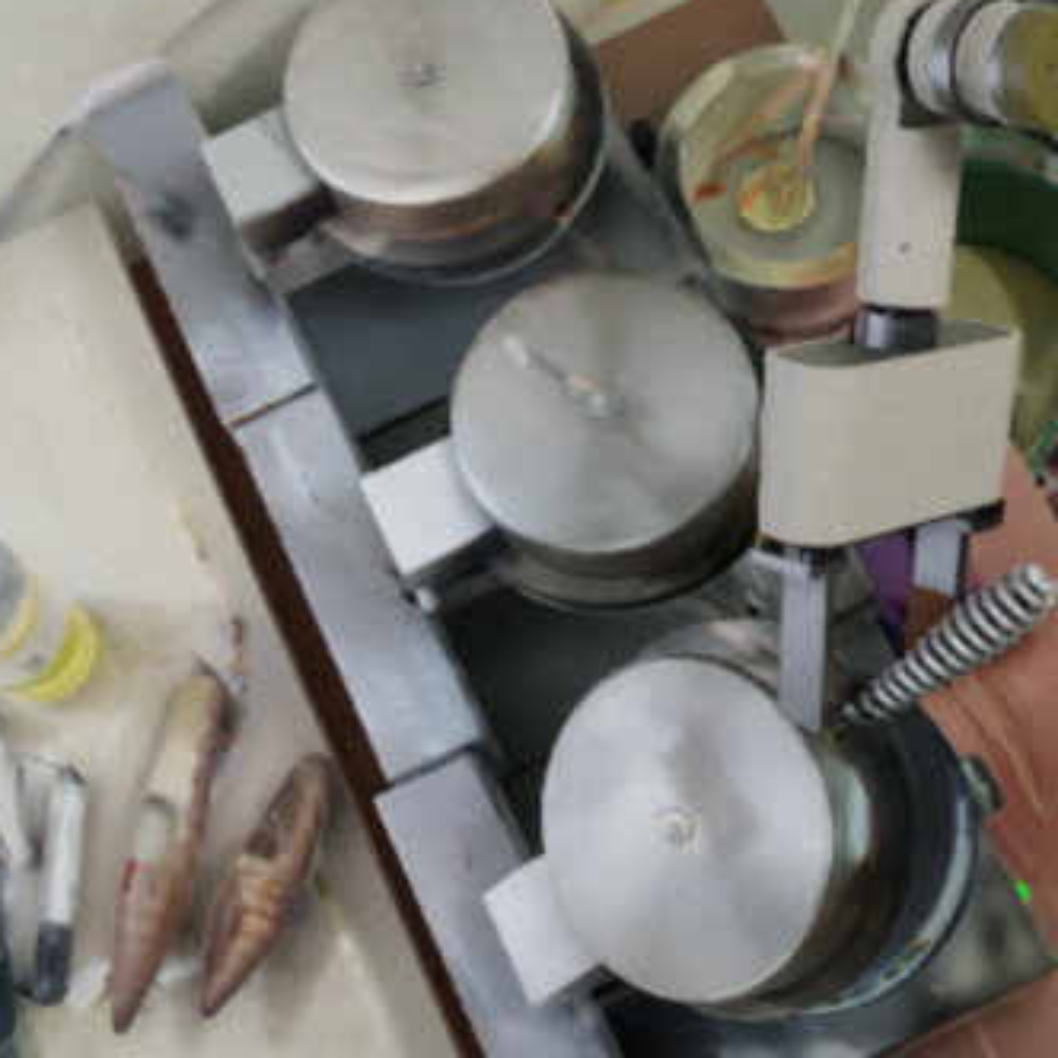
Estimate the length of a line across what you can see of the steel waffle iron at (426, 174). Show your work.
Actual size: about 30.8 cm
Opposite edges: (169, 300), (605, 87)
Size in pixels = sqrt((605 - 169)^2 + (300 - 87)^2) = 485 px
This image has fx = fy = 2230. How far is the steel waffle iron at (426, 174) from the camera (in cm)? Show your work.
Depth = focal length * actual size / size in pixels = 2230 * 30.8 / 485 = 141.6 cm
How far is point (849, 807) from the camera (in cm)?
110.3
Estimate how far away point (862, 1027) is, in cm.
133.0
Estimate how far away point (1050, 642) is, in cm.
148.7
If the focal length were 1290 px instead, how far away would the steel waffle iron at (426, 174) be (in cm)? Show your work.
Depth = focal length * actual size / size in pixels = 1290 * 30.8 / 485 = 81.9 cm
